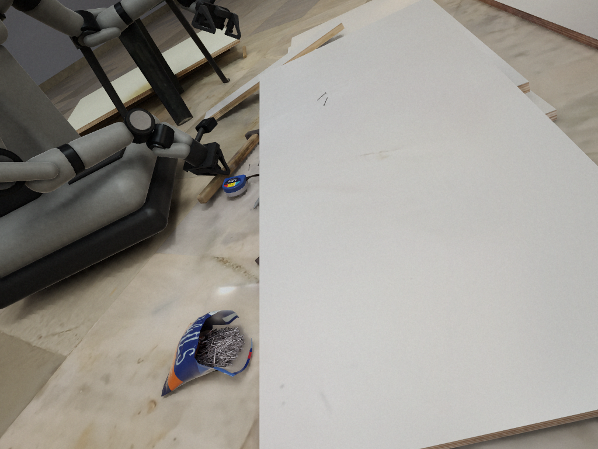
<question>Quick check: how far is the blue tape measure seen at (229, 185) from the black chair legs seen at (148, 55)? (in cm) Answer in JSON.</question>
<answer>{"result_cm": 88.9}</answer>
<question>Estimate how far pixel (413, 118) lies from the blue nail packet seen at (221, 354) in the physical scene. (in cm) Answer in JSON.</question>
<answer>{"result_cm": 54.8}</answer>
<question>Now find how far pixel (264, 95) is from pixel (166, 80). (in cm) Answer in JSON.</question>
<answer>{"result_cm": 69.1}</answer>
